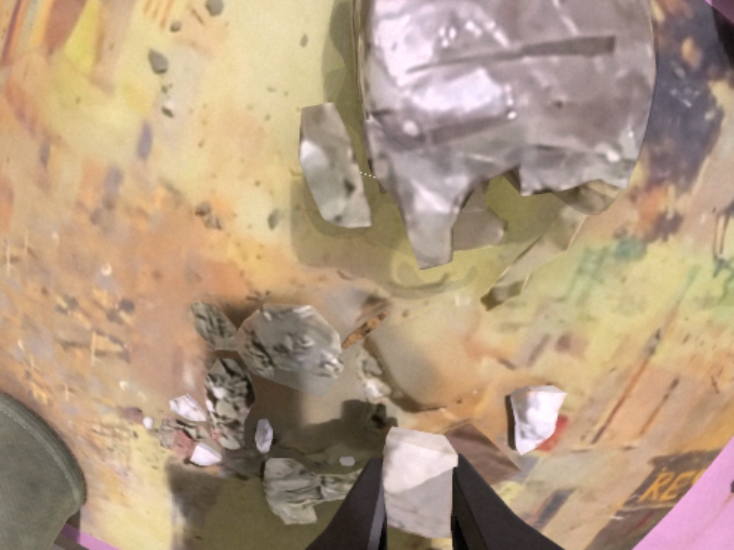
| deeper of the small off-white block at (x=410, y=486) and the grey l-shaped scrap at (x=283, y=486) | the grey l-shaped scrap |
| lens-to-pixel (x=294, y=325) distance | 14.4 cm |
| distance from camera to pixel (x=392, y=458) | 9.5 cm |
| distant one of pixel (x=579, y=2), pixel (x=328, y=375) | pixel (x=328, y=375) |
